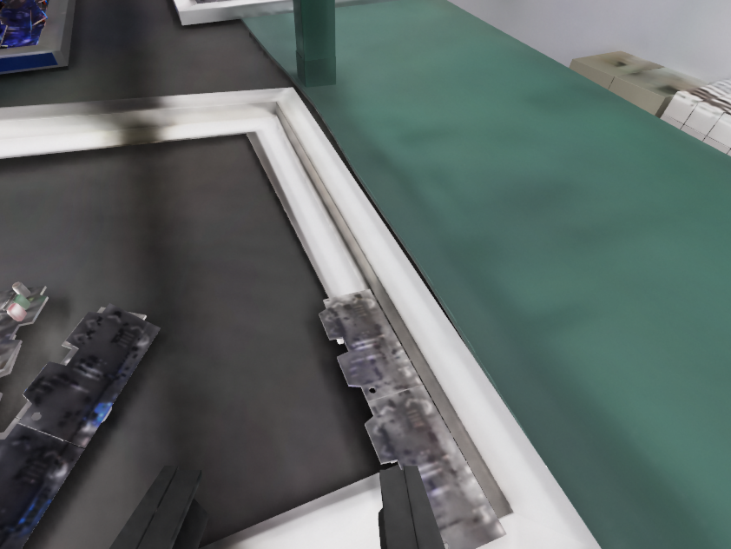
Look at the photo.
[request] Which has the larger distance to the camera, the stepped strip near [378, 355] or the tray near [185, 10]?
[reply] The tray is the farther one.
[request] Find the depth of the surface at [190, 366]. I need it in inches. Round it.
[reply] Somewhere near 10 in.
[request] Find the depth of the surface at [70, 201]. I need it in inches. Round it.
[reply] 14 in from the camera.
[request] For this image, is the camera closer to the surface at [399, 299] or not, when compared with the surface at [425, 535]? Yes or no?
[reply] No.
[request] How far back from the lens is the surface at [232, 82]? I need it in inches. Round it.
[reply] Somewhere near 20 in.
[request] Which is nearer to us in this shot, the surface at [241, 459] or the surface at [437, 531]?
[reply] The surface at [437, 531] is closer to the camera.
